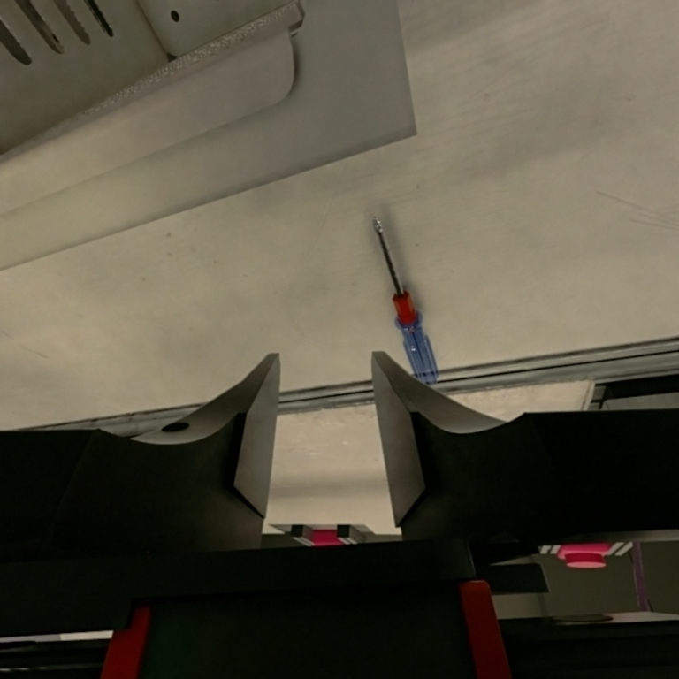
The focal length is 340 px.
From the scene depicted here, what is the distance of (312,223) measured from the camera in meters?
0.205

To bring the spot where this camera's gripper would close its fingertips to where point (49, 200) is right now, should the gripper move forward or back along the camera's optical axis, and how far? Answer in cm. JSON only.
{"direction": "back", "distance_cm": 9.0}

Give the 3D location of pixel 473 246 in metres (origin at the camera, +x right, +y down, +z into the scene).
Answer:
(0.082, -0.057, 0.209)

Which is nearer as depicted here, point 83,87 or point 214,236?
point 83,87

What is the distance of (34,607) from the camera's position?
0.027 meters

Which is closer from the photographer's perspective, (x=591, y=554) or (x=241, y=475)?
(x=241, y=475)

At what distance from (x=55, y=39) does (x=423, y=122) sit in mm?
153

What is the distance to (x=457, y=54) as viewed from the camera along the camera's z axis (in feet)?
0.462

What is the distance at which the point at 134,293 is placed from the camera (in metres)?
0.262

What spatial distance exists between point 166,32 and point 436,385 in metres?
0.315

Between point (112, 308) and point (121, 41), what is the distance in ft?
0.700

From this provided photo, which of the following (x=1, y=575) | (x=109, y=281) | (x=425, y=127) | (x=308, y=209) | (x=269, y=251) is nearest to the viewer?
(x=1, y=575)

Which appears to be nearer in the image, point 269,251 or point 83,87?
point 83,87

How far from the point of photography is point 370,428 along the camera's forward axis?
15.88 inches

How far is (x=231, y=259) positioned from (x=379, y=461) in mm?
362

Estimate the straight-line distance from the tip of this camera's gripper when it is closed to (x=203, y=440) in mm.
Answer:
86

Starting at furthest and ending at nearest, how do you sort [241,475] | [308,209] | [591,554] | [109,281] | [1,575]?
[591,554] → [109,281] → [308,209] → [241,475] → [1,575]

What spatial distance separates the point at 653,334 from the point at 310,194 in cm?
27.0

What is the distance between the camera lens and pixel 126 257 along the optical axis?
236 millimetres

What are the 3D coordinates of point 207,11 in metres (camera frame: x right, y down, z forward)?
(-0.047, -0.118, 0.122)

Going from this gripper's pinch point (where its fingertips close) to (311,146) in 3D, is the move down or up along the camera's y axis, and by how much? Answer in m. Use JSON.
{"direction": "up", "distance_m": 0.034}

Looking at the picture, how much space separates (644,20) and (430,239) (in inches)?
4.54

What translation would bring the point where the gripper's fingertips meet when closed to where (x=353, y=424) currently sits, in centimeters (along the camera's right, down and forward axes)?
(2.3, 9.4, 25.0)

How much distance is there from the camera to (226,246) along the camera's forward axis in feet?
0.729

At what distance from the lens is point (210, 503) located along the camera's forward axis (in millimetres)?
71

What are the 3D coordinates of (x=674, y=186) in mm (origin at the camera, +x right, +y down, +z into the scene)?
(170, -78, 174)

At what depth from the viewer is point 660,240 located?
7.74 inches
